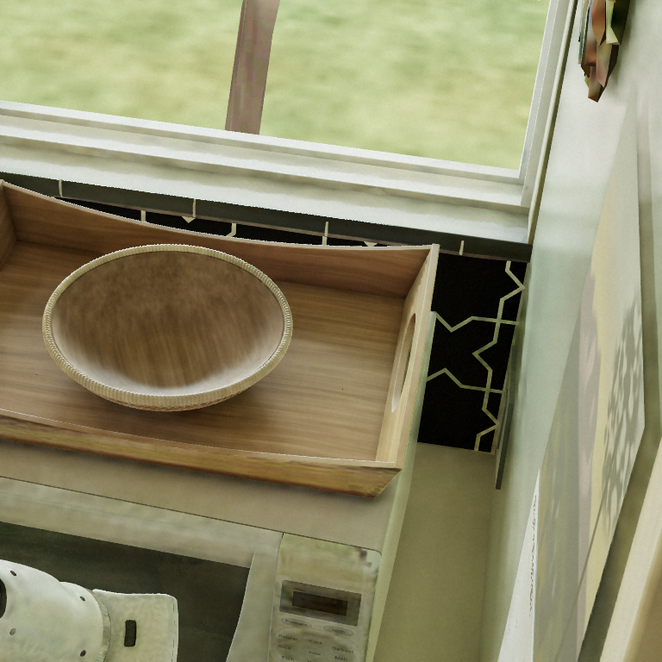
Seen from the camera, of pixel (x=287, y=218) and pixel (x=635, y=184) the further one is pixel (x=287, y=218).
From the look of it, the round shallow container at pixel (x=127, y=349) is five feet from the camera.
The range from the camera to pixel (x=79, y=370) is five feet.
The Euclidean distance from pixel (x=635, y=184) to the round shallow container at pixel (x=127, y=349) measures three feet.
The camera sees pixel (x=277, y=247) at a depth of six feet.
